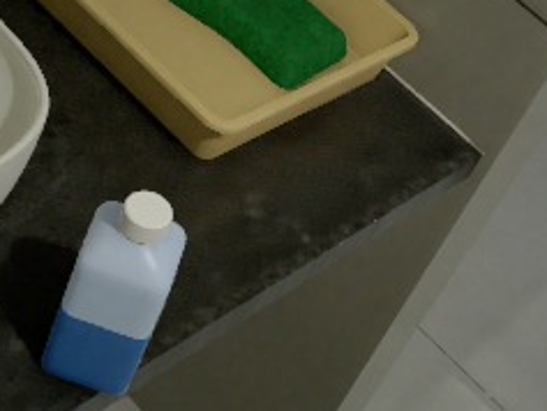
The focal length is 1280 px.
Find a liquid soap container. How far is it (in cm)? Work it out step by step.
Location: (84, 347)
Edges: (69, 282), (159, 315)
Span in pixels = sqrt((159 - 69)^2 + (315 - 282)^2) = 96 px
Physical span: about 6.4 cm
Distance = focal length * physical span / span in pixels = 1280 * 6.4 / 96 = 85.3 cm
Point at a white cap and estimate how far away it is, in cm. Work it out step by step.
Location: (155, 215)
Edges: (122, 207), (168, 226)
Span in pixels = sqrt((168 - 122)^2 + (226 - 207)^2) = 50 px
Physical span: about 3.2 cm
Distance = focal length * physical span / span in pixels = 1280 * 3.2 / 50 = 81.9 cm
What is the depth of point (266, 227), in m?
1.11
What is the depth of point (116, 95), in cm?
116.3
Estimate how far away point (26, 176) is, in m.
1.06
